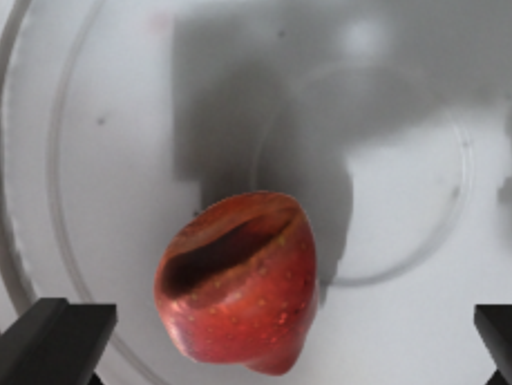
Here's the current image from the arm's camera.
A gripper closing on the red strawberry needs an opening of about 3.4 centimeters.
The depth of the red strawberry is 12.7 centimeters.
